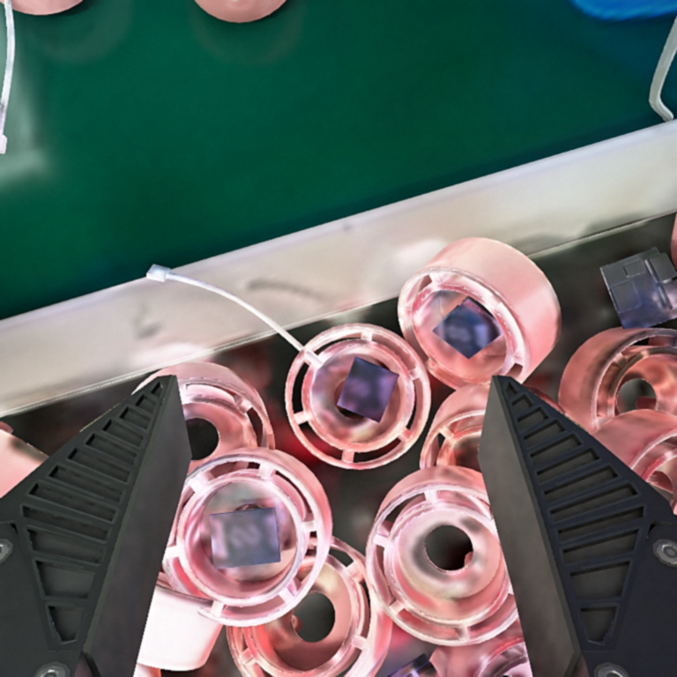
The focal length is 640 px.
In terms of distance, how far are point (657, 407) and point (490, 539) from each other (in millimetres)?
84

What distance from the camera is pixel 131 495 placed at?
121mm

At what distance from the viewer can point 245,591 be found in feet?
0.705

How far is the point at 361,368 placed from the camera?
24.3 cm

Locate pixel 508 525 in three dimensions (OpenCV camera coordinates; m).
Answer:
(0.036, 0.040, 0.136)

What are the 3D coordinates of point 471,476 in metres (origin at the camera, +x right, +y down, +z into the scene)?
(0.046, 0.048, 0.224)

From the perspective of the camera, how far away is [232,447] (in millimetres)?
243

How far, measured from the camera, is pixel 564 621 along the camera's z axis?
0.333 feet

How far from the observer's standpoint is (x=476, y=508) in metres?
0.214

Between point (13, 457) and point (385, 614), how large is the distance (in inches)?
5.39

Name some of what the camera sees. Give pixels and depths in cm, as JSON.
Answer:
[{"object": "pink short cylinder", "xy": [368, 392], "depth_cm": 24.5}, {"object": "grey-white cord", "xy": [665, 59], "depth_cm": 21.3}]

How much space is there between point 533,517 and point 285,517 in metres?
0.122

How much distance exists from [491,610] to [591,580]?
0.376ft

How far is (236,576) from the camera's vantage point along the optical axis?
0.734 feet

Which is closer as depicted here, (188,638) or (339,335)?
(188,638)

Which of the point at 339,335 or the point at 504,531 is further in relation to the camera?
the point at 339,335

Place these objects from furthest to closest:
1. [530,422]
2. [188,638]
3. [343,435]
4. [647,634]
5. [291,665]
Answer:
[343,435], [291,665], [188,638], [530,422], [647,634]

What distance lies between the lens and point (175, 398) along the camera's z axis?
148mm
